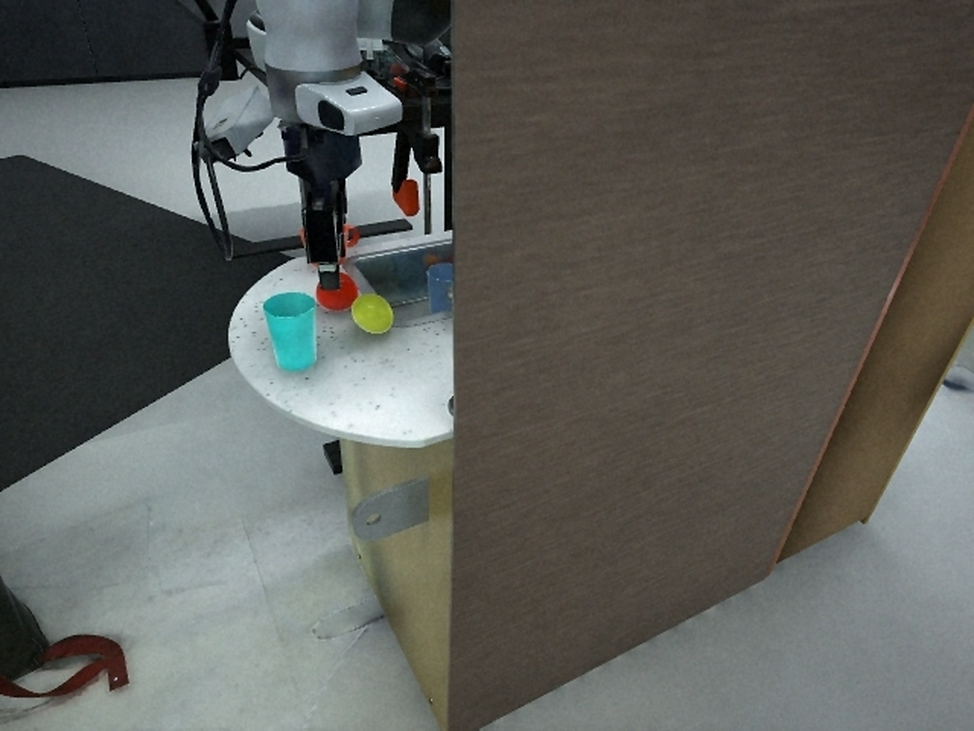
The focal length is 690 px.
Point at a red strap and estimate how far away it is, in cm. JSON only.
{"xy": [17, 652], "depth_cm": 100.3}
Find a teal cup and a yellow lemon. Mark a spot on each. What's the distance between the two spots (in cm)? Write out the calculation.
Teal cup: at (282, 323), depth ≈ 65.2 cm
Yellow lemon: at (372, 316), depth ≈ 72.4 cm
Gap in the image plane ≈ 7.3 cm
Depth gap = 72.4 - 65.2 = 7.2 cm
Distance = sqrt(gap in the image plane^2 + depth gap^2) = sqrt(7.3^2 + 7.2^2) = 10.3 cm
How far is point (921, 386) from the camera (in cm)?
110.5
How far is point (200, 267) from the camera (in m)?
2.02
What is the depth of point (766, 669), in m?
1.07
